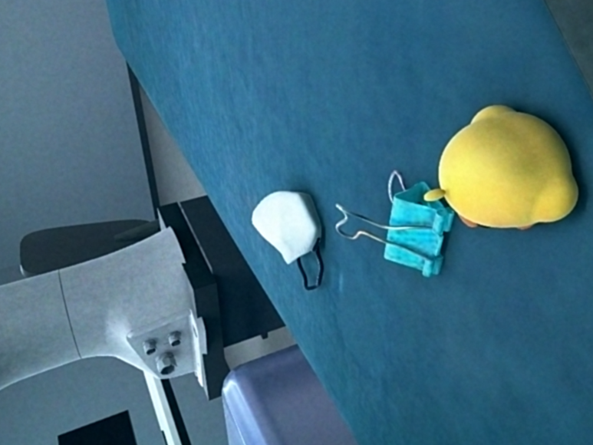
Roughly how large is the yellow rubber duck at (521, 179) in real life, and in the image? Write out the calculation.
Actual size: about 3.6 cm
Edges: (445, 146), (576, 203)
Size in pixels = sqrt((576 - 445)^2 + (203 - 146)^2) = 143 px
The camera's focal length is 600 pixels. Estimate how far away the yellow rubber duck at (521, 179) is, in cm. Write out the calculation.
Distance from the camera = focal length * actual size / size in pixels = 600 * 3.6 / 143 = 15.1 cm
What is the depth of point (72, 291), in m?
0.693
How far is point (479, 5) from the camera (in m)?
0.177
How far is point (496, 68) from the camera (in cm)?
17.7
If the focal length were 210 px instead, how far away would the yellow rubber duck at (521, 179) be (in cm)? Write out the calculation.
Distance from the camera = focal length * actual size / size in pixels = 210 * 3.6 / 143 = 5.3 cm
